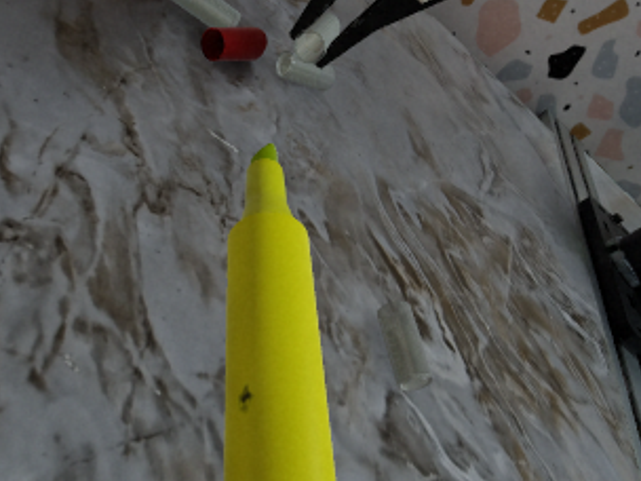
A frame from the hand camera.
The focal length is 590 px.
### From this vantage point, how far off is the red pen cap @ <249, 39>?
around 31.6 cm

### I need the depth offset of the spot at <471, 13> relative to the spot at <488, 414>, please.
around 47.9 cm

### The spot at <142, 77> is how far from the camera?
around 26.0 cm

### Give the 3D distance separating the red pen cap @ <249, 39> and the spot at <49, 39>.
around 11.2 cm

### What's the camera depth reading for the spot at <523, 471>?
around 28.0 cm

### The spot at <49, 39> vs the spot at <397, 197>: is the first one farther from the camera?
nope

### How far away does the spot at <127, 408> sit from the point where this was shot?
around 15.9 cm

